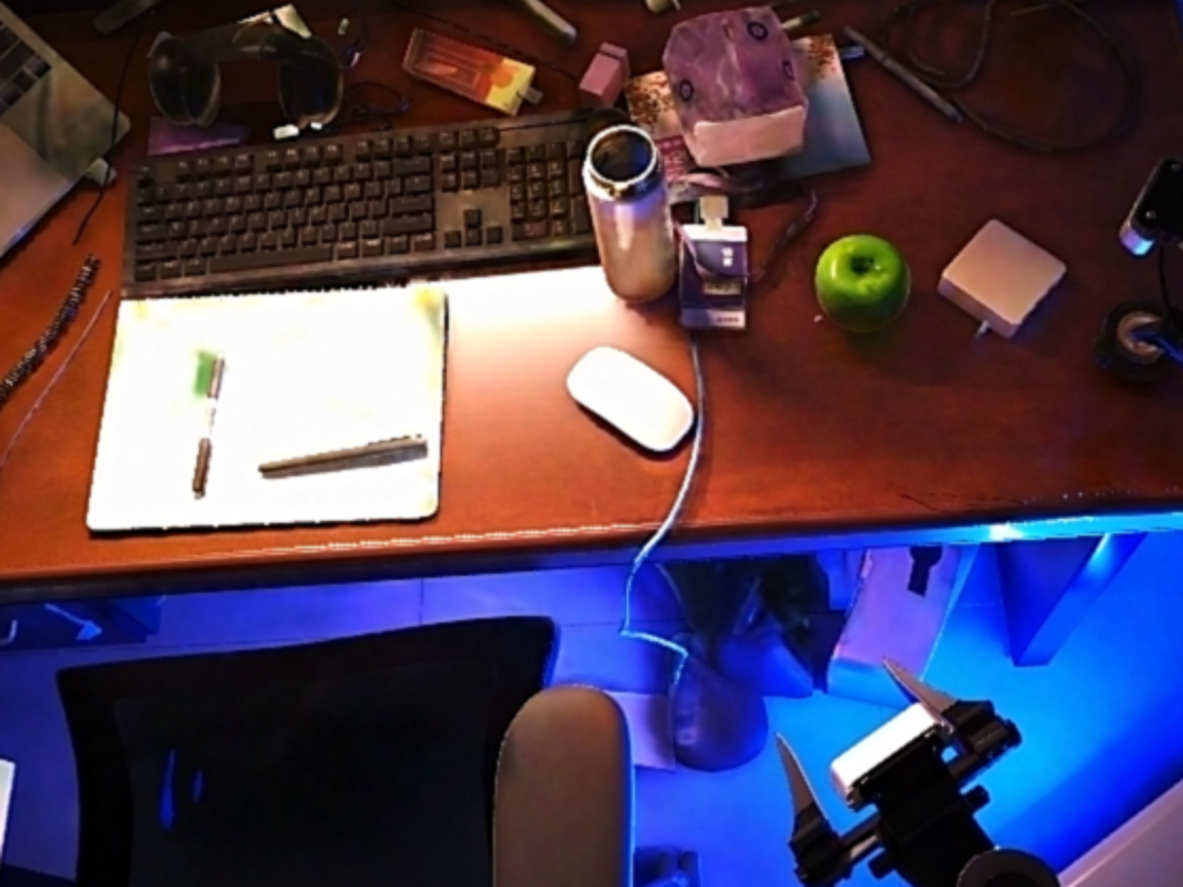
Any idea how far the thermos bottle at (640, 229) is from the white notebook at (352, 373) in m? approx. 0.30 m
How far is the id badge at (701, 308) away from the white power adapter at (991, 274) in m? approx. 0.25 m
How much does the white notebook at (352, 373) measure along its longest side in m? approx. 0.31 m
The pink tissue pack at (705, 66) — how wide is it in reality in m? approx. 0.11 m
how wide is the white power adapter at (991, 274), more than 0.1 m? no
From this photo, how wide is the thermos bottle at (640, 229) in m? approx. 0.06 m
